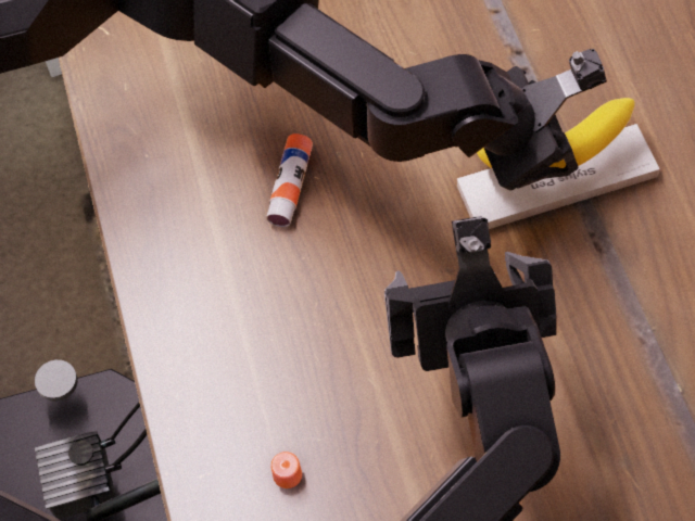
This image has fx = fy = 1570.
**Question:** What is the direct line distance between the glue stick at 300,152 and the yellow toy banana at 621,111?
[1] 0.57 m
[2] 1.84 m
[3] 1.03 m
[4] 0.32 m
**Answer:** [4] 0.32 m

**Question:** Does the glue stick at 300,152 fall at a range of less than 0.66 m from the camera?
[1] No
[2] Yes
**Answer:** [1] No

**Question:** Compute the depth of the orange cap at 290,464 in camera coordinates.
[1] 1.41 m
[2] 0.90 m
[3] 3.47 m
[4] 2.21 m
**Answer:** [1] 1.41 m

